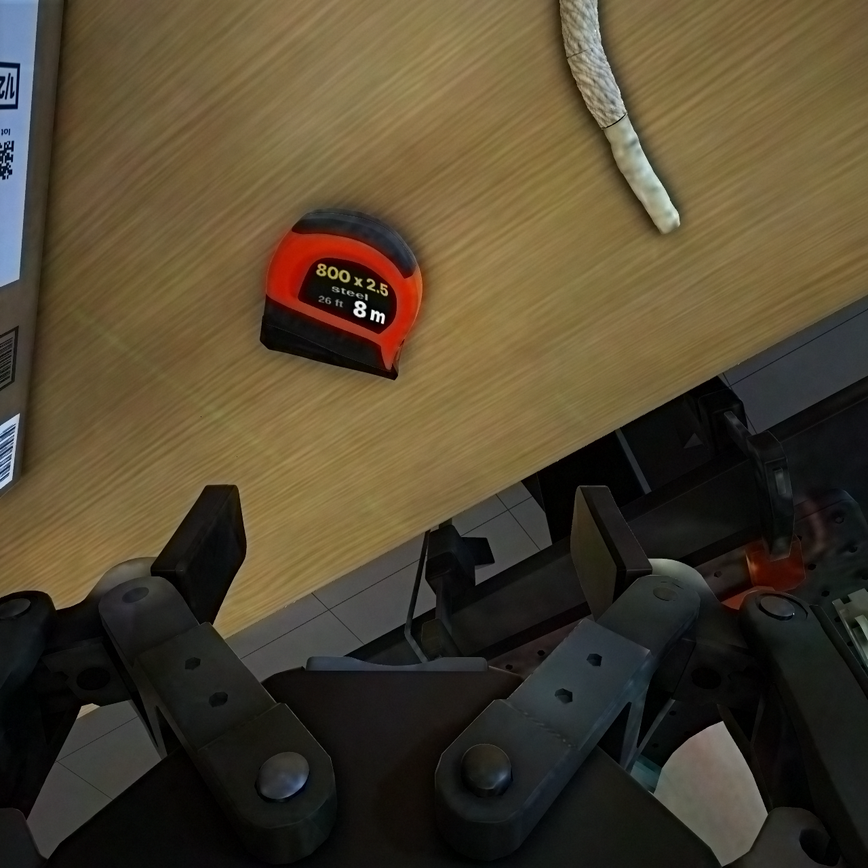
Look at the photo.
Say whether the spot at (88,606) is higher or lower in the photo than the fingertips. lower
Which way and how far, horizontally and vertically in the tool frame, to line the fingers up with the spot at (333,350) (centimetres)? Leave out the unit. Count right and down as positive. [-4.7, 2.0]
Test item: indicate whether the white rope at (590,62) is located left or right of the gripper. right
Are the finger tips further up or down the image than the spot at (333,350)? down
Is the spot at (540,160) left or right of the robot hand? right
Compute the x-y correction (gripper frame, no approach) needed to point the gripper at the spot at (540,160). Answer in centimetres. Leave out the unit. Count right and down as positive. [6.2, -7.3]
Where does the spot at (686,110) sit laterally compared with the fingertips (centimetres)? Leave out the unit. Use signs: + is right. 13.3
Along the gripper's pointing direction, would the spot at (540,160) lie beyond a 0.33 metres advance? nope
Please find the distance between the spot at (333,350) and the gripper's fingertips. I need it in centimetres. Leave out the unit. 18.6
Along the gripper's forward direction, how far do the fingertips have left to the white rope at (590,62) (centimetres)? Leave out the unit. 19.3
